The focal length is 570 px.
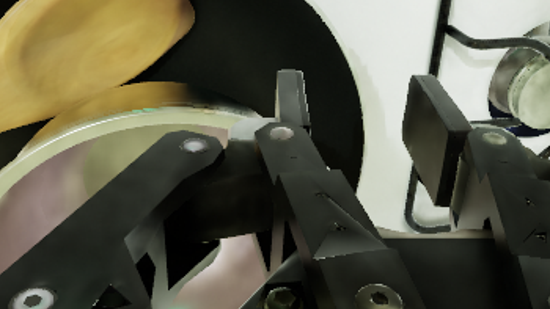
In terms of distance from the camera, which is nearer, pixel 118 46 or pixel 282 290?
pixel 282 290

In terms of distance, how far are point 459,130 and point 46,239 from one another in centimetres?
9.3

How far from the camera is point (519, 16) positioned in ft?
1.321

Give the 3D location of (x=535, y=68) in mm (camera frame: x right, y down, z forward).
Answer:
(189, -63, 414)

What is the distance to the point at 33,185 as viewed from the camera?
299 millimetres

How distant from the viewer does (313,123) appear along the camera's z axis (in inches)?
12.99

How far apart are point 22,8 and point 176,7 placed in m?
0.071

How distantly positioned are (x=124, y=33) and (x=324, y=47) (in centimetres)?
9.8

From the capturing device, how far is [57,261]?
0.087m

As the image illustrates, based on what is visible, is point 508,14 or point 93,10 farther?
point 508,14

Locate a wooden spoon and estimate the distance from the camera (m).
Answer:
[82, 30], 0.262 m

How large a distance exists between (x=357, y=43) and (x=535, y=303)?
0.954 ft

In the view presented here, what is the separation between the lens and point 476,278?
92 millimetres

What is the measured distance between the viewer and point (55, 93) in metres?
0.271

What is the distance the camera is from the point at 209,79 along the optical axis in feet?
1.017

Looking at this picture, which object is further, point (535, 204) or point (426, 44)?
point (426, 44)

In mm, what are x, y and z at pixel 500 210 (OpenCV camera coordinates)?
(38, 9, 98)

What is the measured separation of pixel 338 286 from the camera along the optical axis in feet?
0.259
